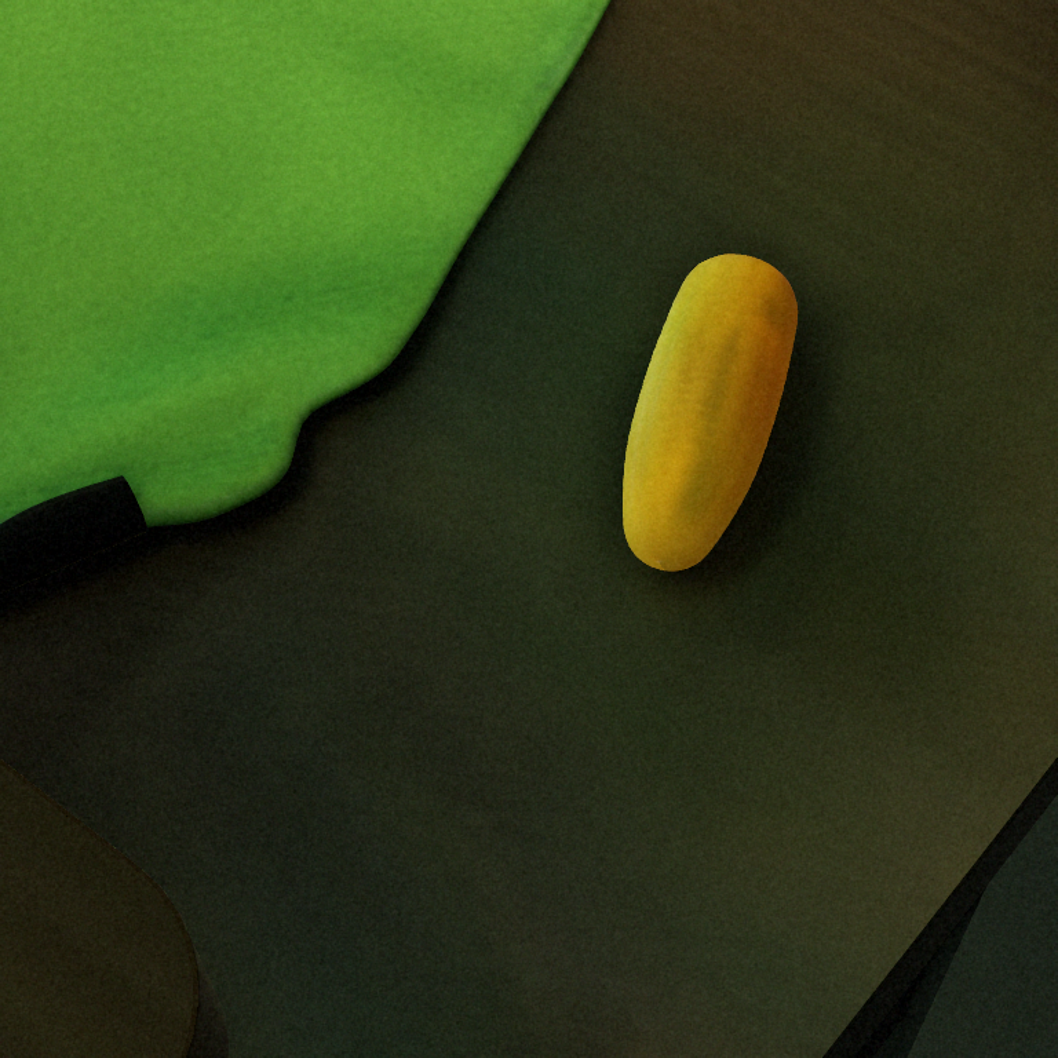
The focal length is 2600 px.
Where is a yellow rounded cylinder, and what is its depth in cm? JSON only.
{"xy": [730, 387], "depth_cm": 35.4}
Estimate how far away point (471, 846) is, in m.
0.340
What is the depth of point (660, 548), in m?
0.348
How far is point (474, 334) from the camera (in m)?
0.384
